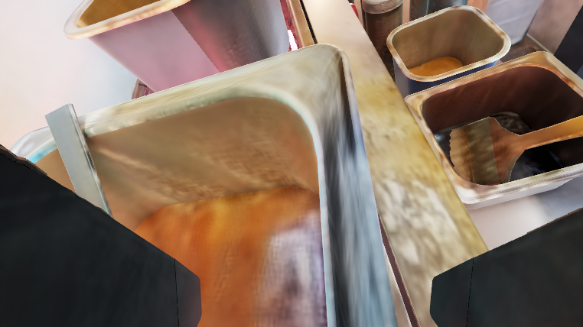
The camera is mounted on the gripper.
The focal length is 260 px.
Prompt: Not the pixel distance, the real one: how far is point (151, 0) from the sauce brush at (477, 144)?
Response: 401 mm

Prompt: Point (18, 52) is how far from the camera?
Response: 285 mm

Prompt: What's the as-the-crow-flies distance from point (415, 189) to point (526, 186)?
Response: 148 mm

